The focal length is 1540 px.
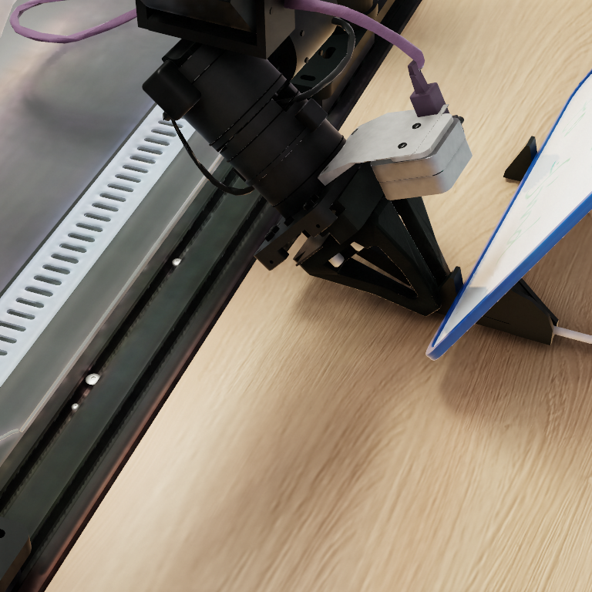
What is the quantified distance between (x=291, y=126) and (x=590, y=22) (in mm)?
388

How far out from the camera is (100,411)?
844mm

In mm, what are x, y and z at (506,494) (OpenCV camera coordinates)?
(109, 103, 794)

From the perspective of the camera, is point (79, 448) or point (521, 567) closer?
point (521, 567)

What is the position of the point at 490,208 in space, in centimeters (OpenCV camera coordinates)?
(12.4, -5.6, 97.8)

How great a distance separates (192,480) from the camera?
0.805 meters

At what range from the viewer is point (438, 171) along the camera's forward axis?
80.3 centimetres

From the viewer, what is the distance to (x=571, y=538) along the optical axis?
0.771 meters

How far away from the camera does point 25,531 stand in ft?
2.465

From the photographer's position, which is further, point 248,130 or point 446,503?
point 248,130

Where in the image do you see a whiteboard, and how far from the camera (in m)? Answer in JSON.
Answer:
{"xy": [558, 202], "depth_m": 0.799}

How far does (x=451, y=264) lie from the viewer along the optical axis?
93.7cm

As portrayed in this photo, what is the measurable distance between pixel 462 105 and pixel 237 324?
0.271 metres

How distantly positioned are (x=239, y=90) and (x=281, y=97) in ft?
0.102

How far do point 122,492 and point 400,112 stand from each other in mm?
258

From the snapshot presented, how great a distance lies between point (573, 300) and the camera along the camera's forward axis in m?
0.909

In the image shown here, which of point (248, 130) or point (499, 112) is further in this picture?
point (499, 112)

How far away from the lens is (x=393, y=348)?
2.886 ft
